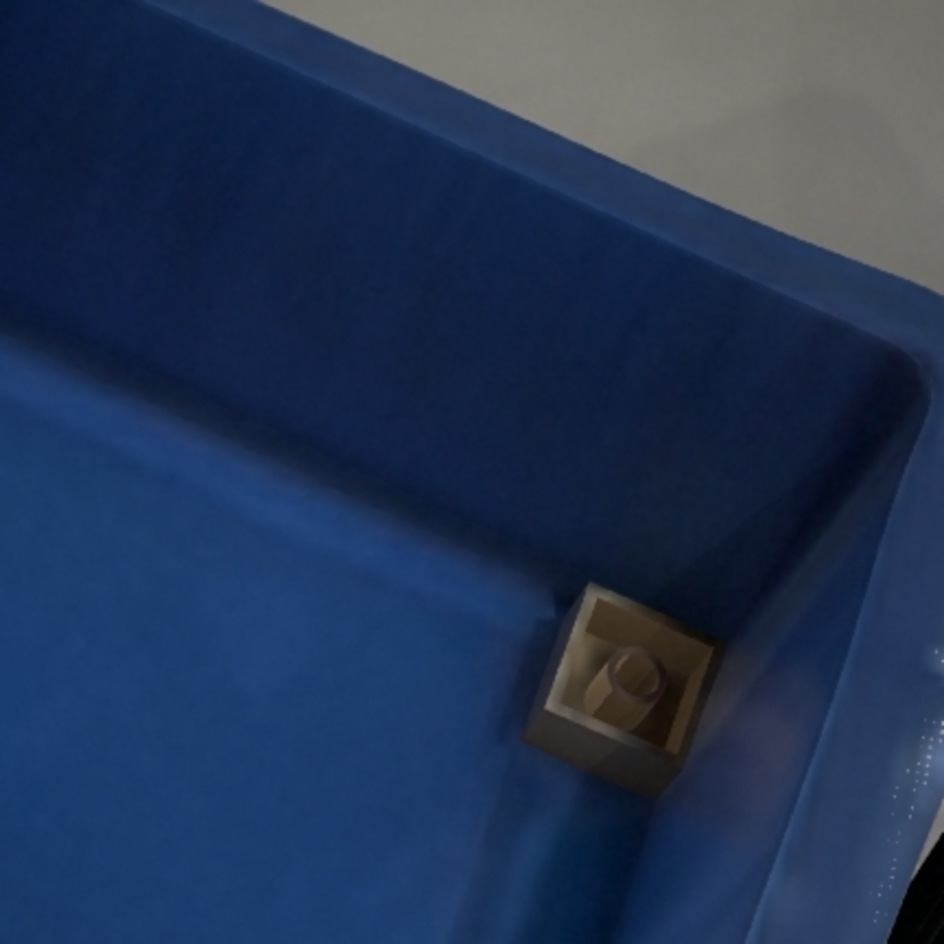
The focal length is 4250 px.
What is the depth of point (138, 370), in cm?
45.5
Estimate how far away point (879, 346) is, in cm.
40.2
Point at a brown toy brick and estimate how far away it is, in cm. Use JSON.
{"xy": [608, 709], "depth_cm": 44.0}
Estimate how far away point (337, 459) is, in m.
0.45
